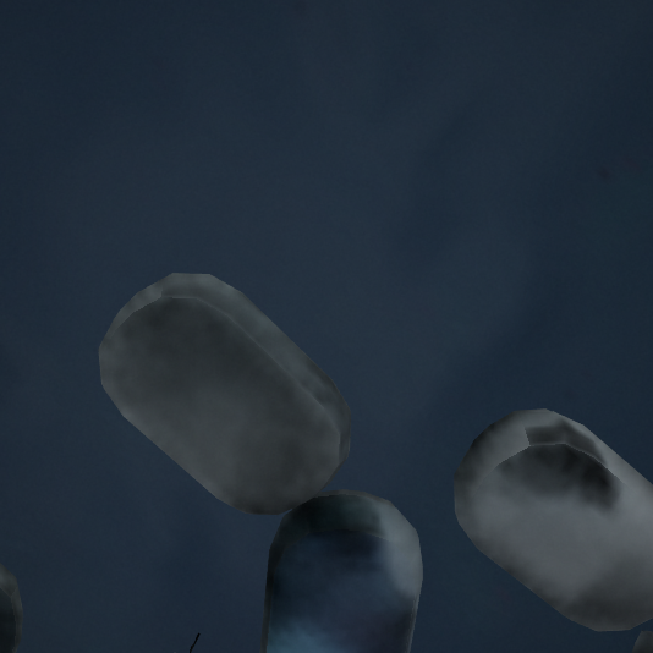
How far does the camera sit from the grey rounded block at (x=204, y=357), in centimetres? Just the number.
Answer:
8.9
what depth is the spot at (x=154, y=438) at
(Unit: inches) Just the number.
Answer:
3.7
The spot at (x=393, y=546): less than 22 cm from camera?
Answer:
Yep
